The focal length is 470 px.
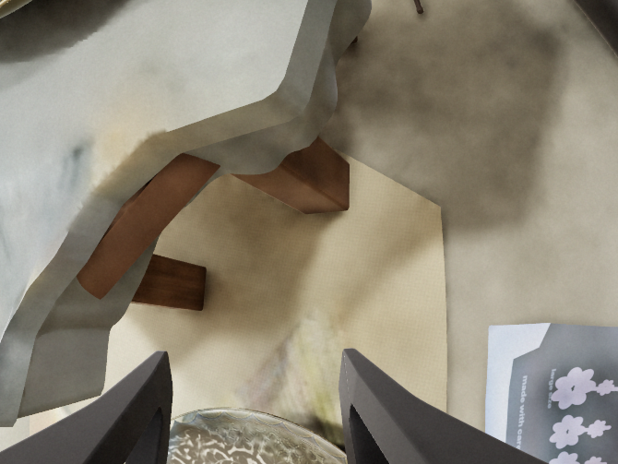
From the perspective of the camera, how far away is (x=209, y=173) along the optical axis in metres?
0.233

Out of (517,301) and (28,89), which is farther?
(517,301)

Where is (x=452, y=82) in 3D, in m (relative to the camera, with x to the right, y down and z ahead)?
(0.121, -0.120, 0.360)

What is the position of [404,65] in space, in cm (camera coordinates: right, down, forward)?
(8.5, -14.3, 38.3)

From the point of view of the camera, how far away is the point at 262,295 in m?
0.396

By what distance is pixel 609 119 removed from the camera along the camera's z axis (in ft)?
0.973

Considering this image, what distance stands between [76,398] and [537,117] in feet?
1.261

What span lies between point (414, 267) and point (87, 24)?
0.271 meters

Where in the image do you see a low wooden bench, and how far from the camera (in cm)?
[173, 179], 22.0 cm

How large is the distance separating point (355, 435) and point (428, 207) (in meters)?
0.267

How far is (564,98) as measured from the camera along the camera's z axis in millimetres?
315

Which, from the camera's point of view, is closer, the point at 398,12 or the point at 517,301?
the point at 517,301

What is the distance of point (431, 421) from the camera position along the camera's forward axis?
72 mm

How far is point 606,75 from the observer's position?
30.1cm

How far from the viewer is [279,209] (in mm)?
406

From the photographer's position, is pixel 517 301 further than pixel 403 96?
No

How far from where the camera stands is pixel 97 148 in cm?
19.0
